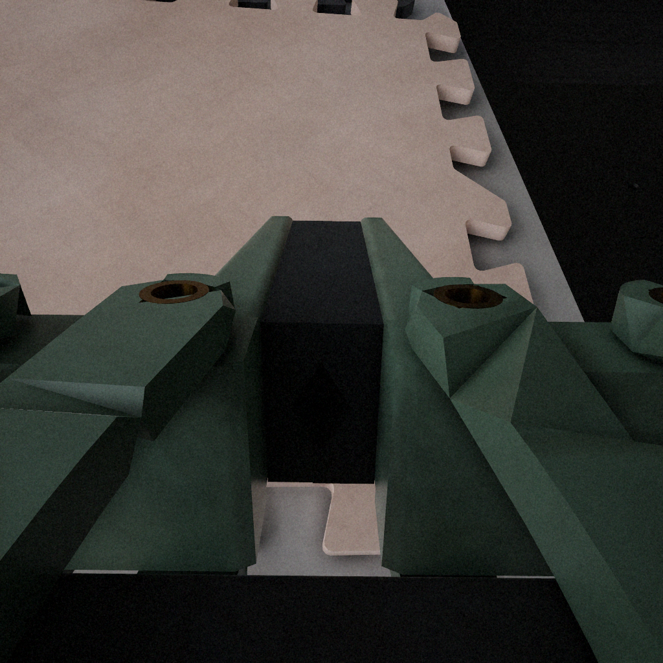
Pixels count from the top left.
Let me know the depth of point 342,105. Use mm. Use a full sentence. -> In this image, the depth of point 342,105 is roughly 252 mm.
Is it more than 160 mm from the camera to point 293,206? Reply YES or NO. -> YES.
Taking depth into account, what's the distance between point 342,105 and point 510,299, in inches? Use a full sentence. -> Between point 342,105 and point 510,299, the distance is 9.2 in.
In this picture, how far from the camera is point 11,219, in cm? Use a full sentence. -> Point 11,219 appears at a camera distance of 20.0 cm.
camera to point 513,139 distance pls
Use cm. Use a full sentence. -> From the lens, point 513,139 is about 53.6 cm away.
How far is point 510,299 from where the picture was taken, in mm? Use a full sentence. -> Along the camera's viewing axis, point 510,299 is 46 mm out.
